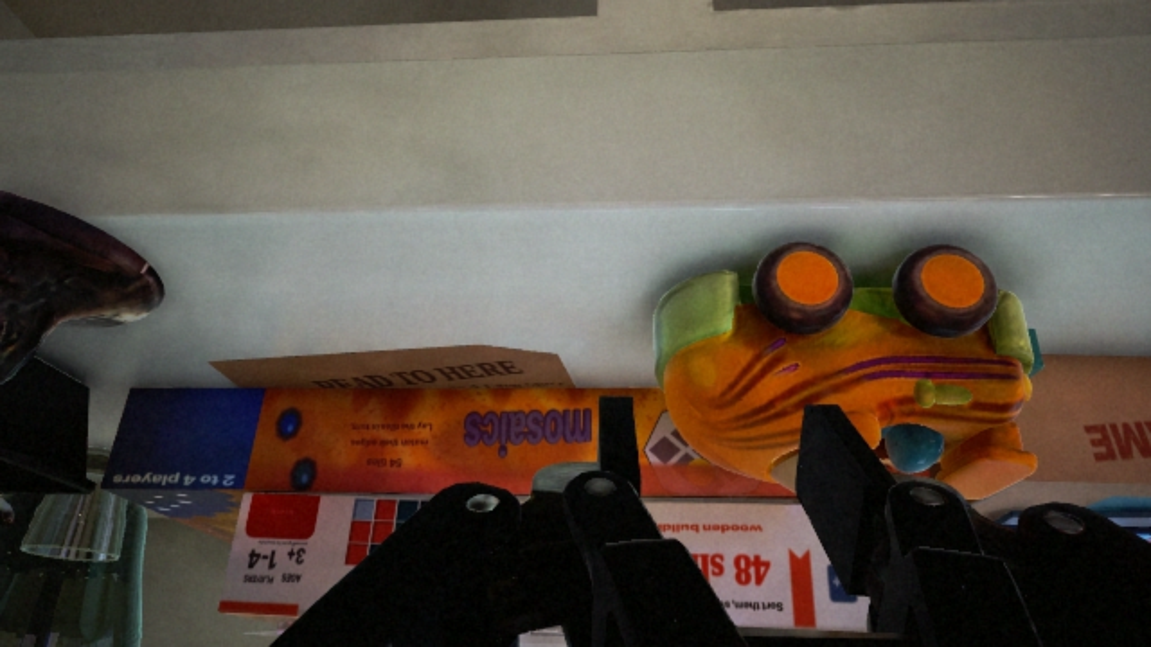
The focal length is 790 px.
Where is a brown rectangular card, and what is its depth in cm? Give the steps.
Position in the image: (493, 363)
Edges: (214, 366), (564, 366)
Size in the image = 564 - 214 = 350 px
Actual size ≈ 15.9 cm
Distance from the camera = focal length × actual size / size in the image = 790 × 15.9 / 350 = 35.9 cm
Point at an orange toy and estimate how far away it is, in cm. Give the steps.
Position in the image: (741, 367)
Edges: (654, 364), (1033, 373)
Size in the image = √((1033 - 654)² + (373 - 364)²) = 379 px
Actual size ≈ 11.9 cm
Distance from the camera = focal length × actual size / size in the image = 790 × 11.9 / 379 = 24.8 cm
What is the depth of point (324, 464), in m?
0.36
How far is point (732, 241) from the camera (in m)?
0.25
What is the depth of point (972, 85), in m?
0.24
